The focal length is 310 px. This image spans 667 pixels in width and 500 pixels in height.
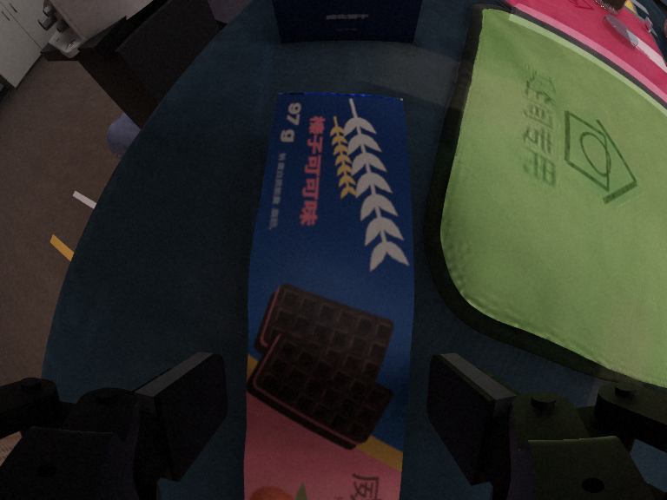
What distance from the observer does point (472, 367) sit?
0.068 m

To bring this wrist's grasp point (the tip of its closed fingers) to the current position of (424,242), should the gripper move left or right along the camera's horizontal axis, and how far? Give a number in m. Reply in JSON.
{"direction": "right", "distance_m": 0.045}

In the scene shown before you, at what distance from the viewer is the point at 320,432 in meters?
0.083

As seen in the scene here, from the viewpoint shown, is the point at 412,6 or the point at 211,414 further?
the point at 412,6

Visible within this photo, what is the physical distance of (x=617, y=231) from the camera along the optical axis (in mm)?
134

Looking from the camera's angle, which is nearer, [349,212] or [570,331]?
[349,212]

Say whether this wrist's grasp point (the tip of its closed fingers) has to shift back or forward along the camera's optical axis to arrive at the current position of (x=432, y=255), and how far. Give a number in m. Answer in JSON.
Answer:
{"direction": "forward", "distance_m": 0.054}

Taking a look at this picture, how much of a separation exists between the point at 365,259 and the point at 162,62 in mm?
363

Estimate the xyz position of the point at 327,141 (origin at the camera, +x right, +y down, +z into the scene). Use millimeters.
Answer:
(-2, -41, 110)

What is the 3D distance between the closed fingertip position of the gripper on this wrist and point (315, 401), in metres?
0.007

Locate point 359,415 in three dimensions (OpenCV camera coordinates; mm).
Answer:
(8, 51, 84)

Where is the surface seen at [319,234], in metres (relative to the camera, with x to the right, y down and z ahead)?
(-0.005, -0.005, 0.100)

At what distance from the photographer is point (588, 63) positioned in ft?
0.568

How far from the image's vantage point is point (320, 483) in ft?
0.257

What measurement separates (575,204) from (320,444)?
0.181m

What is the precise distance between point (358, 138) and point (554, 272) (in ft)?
0.400

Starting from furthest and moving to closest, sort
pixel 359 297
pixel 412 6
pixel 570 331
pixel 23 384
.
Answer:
pixel 412 6 > pixel 570 331 > pixel 359 297 > pixel 23 384

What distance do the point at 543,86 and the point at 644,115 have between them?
0.138 meters

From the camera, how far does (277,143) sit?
11.0 cm

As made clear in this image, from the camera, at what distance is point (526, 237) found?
5.42 inches

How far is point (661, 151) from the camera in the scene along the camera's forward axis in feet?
0.484

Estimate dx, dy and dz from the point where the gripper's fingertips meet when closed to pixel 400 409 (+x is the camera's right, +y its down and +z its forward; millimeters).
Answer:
(23, 8, 0)

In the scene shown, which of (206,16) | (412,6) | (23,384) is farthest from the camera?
(206,16)

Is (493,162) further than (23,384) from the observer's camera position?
Yes

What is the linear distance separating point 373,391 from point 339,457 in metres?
0.025

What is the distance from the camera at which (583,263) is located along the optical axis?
0.132 metres

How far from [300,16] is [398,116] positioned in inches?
4.83
